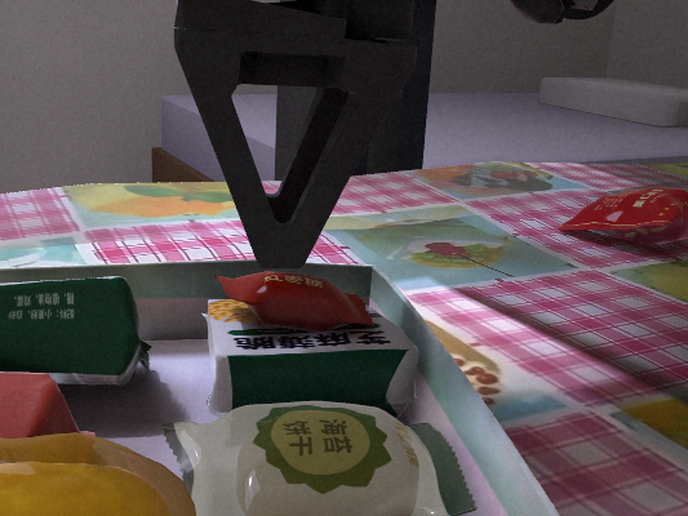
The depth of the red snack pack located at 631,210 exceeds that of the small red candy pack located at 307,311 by 231 millimeters.
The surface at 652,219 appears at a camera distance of 489 millimeters.
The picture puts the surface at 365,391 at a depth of 272 millimeters.
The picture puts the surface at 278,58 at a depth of 236 millimeters.
